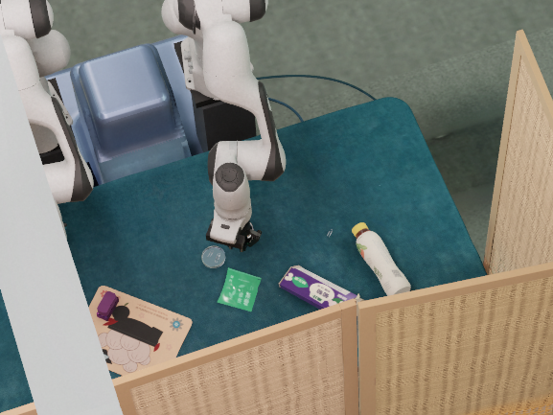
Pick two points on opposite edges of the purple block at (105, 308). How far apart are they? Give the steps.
Physical span ≈ 6.9 cm
Edge pixels: (101, 318), (113, 293)
Span in pixels = √((113 − 101)² + (318 − 293)²) = 28 px
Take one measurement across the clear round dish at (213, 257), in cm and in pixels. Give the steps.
Physical span ≈ 6.1 cm
Edge pixels: (201, 257), (225, 257)
Span in pixels = 225 − 201 = 24 px
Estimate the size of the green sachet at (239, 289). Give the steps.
Physical span ≈ 8.2 cm
Edge pixels: (224, 285), (255, 295)
Span in pixels = √((255 − 224)² + (295 − 285)²) = 33 px
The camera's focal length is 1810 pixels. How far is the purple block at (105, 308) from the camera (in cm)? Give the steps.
Depth = focal length × physical span ÷ span in pixels = 1810 × 6.9 ÷ 28 = 446.0 cm
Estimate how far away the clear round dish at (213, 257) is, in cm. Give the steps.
Depth = focal length × physical span ÷ span in pixels = 1810 × 6.1 ÷ 24 = 460.0 cm
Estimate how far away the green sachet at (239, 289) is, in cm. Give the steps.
Depth = focal length × physical span ÷ span in pixels = 1810 × 8.2 ÷ 33 = 449.8 cm
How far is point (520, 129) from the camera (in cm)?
391.9
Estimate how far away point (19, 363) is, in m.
4.441
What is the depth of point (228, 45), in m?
4.127
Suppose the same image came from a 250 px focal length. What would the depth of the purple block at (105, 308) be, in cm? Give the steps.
Depth = focal length × physical span ÷ span in pixels = 250 × 6.9 ÷ 28 = 61.6 cm
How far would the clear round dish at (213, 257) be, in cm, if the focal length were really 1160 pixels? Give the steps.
Depth = focal length × physical span ÷ span in pixels = 1160 × 6.1 ÷ 24 = 294.8 cm
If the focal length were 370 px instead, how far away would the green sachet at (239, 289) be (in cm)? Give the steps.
Depth = focal length × physical span ÷ span in pixels = 370 × 8.2 ÷ 33 = 91.9 cm
